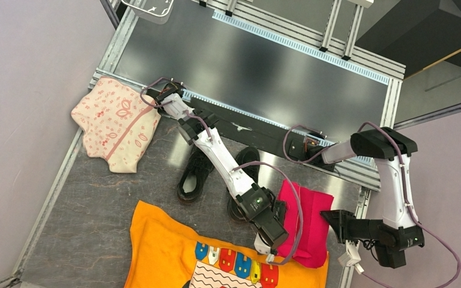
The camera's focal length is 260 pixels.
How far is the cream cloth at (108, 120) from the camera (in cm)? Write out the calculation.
Physical size ~ 28.9 cm
Opposite edges: (80, 101), (147, 147)
Size in the image = sqrt((147 - 80)**2 + (147 - 101)**2) = 81 px
Distance = focal length * physical size / size in the image = 260 * 28.9 / 81 = 92.8 cm
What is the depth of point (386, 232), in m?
0.66
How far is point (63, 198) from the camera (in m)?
0.93
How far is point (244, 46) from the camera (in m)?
1.11
